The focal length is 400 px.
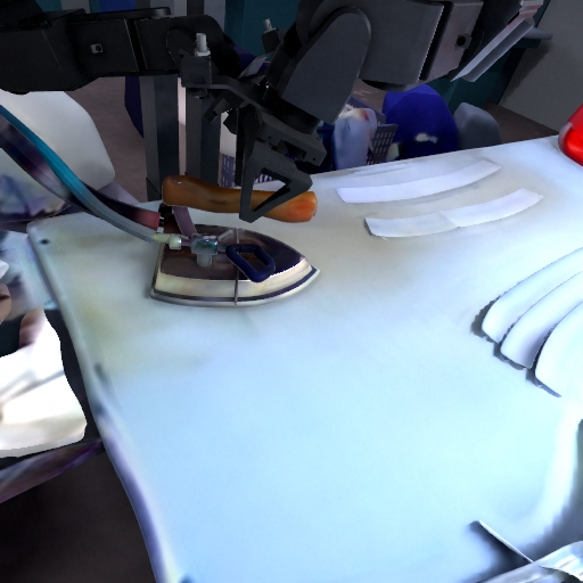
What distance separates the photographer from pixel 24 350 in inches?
13.84

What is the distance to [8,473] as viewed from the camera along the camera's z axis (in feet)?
0.915

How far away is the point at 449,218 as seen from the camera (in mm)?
679

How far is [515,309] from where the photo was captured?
0.527 metres

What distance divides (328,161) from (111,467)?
1703mm

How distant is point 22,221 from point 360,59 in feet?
5.245

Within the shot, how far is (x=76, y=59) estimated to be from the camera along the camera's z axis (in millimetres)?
578

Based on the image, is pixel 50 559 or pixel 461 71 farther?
pixel 50 559

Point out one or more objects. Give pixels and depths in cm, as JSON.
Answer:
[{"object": "white fabric strip", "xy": [512, 306], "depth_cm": 52.8}]

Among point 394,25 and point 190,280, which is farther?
point 190,280

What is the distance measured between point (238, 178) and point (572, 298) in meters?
0.501

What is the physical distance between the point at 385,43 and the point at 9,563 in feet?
3.772

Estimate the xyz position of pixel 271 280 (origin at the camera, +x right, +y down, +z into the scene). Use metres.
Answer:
(-0.023, -0.012, 0.454)

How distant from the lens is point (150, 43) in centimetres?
52.7

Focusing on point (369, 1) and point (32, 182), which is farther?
point (32, 182)

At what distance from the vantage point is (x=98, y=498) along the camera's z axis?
0.954 meters

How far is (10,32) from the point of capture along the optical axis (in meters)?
0.540

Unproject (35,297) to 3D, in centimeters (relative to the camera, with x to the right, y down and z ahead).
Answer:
(-27.0, 0.7, 41.8)
